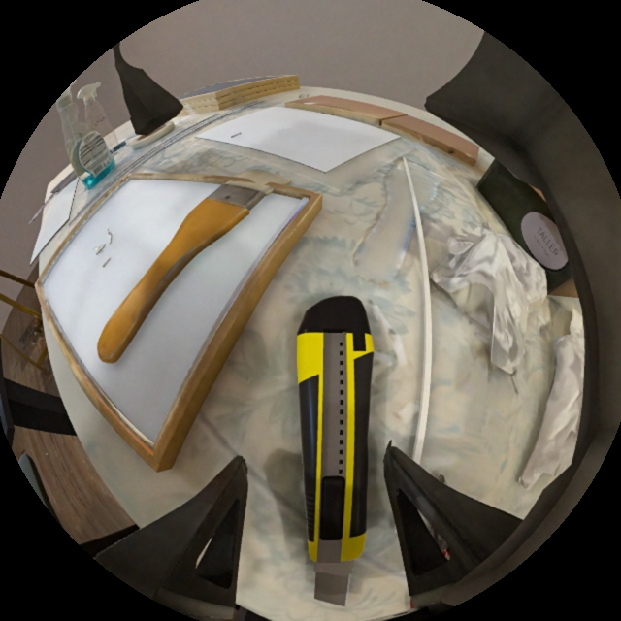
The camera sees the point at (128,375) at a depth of 10 cm.
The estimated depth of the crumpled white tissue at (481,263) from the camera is 10 cm.
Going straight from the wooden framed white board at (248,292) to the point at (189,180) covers 17 cm.
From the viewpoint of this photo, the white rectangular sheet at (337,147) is 23 cm away.
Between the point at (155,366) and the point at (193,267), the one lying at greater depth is the point at (193,267).
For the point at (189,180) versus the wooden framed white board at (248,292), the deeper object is the point at (189,180).
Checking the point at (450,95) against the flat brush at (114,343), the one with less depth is the point at (450,95).
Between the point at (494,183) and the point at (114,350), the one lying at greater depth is the point at (494,183).
